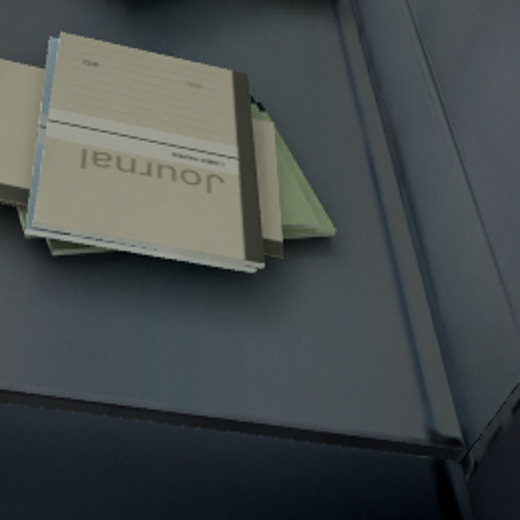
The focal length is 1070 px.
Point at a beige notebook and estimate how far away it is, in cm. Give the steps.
Pixel: (101, 163)
Edge pixels: (46, 129), (256, 168)
Size in pixels = √((256 - 46)² + (168 - 129)²) = 214 px
Real size ≈ 10.2 cm
Depth = focal length · real size / size in pixels = 1070 · 10.2 / 214 = 51.0 cm
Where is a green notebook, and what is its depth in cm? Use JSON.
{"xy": [316, 207], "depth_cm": 54.3}
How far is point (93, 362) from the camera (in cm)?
44.1
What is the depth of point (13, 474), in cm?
39.1
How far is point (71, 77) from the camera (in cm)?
53.2
